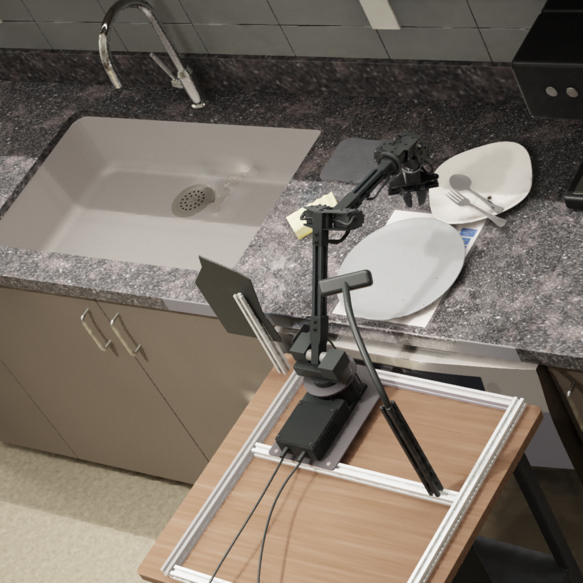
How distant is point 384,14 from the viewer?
3501 millimetres

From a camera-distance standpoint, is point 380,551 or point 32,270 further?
point 32,270

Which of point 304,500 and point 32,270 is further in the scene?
point 32,270

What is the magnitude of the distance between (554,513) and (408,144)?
80.6 cm

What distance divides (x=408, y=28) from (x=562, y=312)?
77.5cm

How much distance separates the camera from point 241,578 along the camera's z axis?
2956mm

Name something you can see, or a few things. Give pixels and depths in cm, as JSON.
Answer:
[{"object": "silver fork", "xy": [467, 202], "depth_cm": 334.2}, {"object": "white dish", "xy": [510, 183], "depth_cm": 334.1}, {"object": "silver utensil", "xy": [461, 179], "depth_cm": 340.1}]

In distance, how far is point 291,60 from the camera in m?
3.759

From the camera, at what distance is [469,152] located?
135.16 inches

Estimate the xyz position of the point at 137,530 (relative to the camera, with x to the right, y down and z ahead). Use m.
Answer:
(-0.399, 0.621, 4.402)

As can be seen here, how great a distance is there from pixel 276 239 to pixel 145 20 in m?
0.726

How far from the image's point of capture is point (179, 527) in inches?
122.01

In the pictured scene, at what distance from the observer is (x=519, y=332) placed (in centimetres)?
306.7

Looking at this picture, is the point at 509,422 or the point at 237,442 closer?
the point at 509,422

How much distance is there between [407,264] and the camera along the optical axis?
10.822 ft

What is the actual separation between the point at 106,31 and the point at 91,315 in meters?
0.632

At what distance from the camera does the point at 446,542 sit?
2.826 metres

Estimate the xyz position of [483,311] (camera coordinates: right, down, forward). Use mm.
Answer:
(355, 36, 3139)
